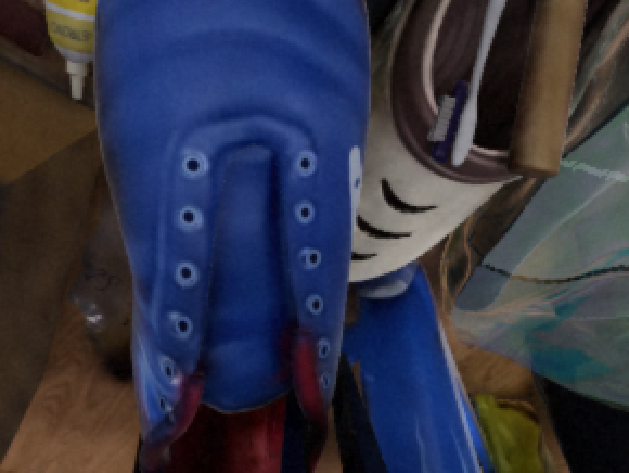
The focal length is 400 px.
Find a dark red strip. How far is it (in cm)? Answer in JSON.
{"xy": [16, 29], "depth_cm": 24.7}
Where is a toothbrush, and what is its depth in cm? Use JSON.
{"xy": [445, 126], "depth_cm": 17.6}
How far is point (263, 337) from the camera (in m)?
0.130
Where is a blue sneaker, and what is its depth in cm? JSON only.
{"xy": [181, 27], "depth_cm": 10.4}
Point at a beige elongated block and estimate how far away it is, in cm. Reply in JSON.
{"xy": [538, 77], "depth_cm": 17.7}
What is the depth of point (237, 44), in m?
0.108
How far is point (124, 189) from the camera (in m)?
0.124
